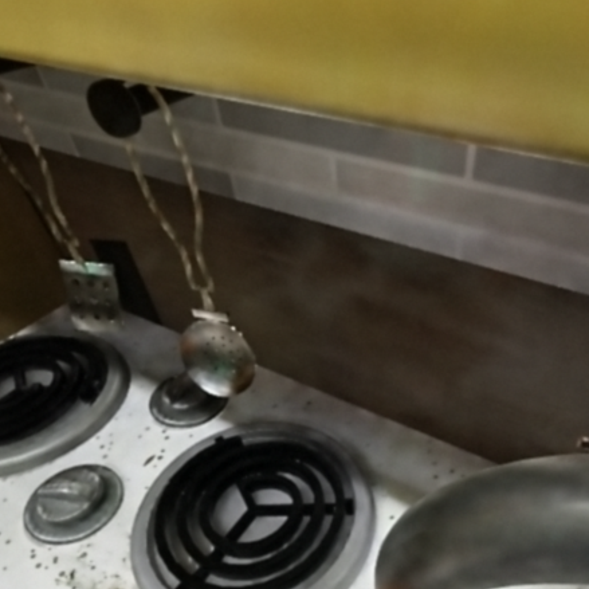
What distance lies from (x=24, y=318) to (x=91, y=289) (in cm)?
16.8

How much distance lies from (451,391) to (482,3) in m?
0.254

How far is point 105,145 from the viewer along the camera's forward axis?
0.291 meters

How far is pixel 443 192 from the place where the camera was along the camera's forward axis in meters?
0.177

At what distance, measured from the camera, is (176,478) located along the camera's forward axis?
0.270 m

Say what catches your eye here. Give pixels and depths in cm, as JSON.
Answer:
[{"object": "hob knob", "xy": [79, 493], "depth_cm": 27.1}, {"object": "hanging spatula", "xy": [75, 266], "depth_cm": 30.7}]

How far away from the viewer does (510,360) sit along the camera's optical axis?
0.218 meters

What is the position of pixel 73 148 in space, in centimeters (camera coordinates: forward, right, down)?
(31.0, -11.0, -6.6)

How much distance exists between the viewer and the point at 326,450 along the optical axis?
0.911ft

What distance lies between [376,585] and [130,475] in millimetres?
250

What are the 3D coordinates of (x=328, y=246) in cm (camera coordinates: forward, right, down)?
(26.0, 2.3, -1.8)

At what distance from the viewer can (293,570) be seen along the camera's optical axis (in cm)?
21.0

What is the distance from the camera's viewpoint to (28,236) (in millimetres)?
437

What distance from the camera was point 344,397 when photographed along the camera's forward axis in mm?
321
